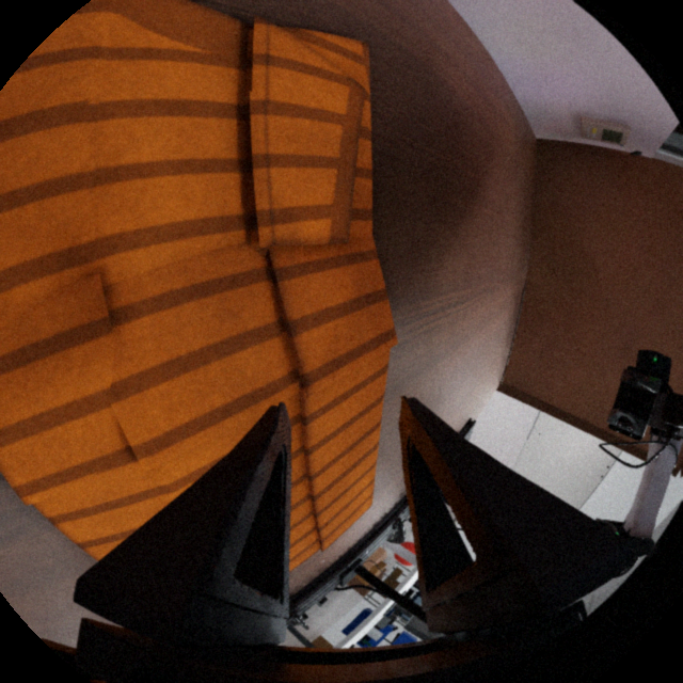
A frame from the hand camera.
sideways + vertical offset from gripper axis to point (314, 34)
Measure in centimeters.
Left by 1.2 cm, up by 16.2 cm.
How far ahead along the tool axis is point (192, 83) from the TCP? Measure in centimeters.
4.8 cm.
How deep is point (314, 34) relative to the fingertips, in the gripper's pointing direction? Measure in centimeters.
9.2 cm.
Still short of point (372, 385) after the jaws advance 10 cm straight ahead?
No.
Please check if the fingers are aligned to point (372, 385) within 2.5 cm.
No.
